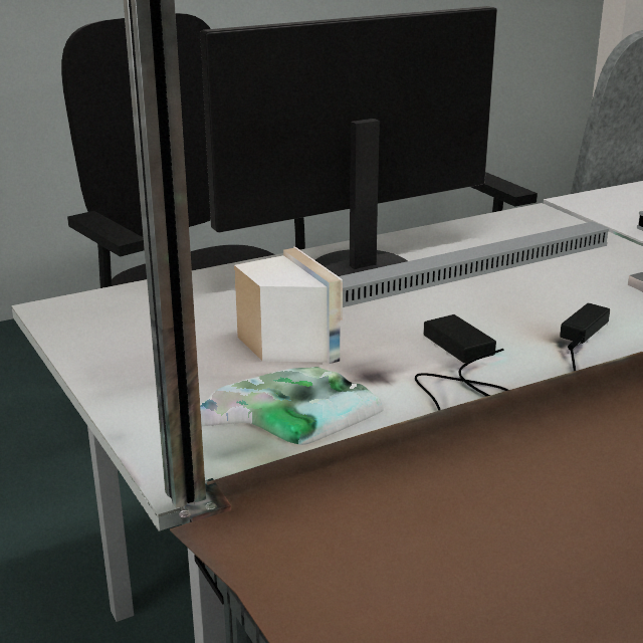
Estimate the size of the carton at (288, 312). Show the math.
Physical size ≈ 19.2 cm
Edge pixels: (288, 249), (288, 361)
Apparent size = 361 - 249 = 112 px
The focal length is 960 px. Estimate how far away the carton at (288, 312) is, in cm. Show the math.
Depth = focal length * physical size / apparent size = 960 * 19.2 / 112 = 164.6 cm
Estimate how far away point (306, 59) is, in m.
1.681
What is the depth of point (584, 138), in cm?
232.1
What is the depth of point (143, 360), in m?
1.566
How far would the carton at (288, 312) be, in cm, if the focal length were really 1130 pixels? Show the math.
Depth = focal length * physical size / apparent size = 1130 * 19.2 / 112 = 193.7 cm
